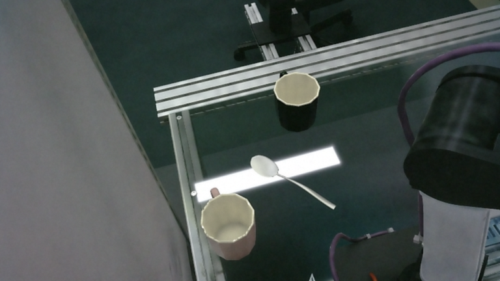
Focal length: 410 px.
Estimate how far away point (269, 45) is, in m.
0.97
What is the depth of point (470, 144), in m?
0.28
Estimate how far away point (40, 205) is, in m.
0.23
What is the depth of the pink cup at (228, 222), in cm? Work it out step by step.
Actual size ≈ 10.4 cm
Edges: (228, 193), (228, 260)
Size in the image = 260 - 193 = 67 px
Distance from the camera = focal length × actual size / size in the image = 410 × 10.4 / 67 = 63.6 cm
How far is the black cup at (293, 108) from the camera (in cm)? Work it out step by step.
Actual size ≈ 11.1 cm
Edges: (291, 131), (298, 73)
Size in the image = √((298 - 291)² + (131 - 73)²) = 58 px
Distance from the camera = focal length × actual size / size in the image = 410 × 11.1 / 58 = 78.5 cm
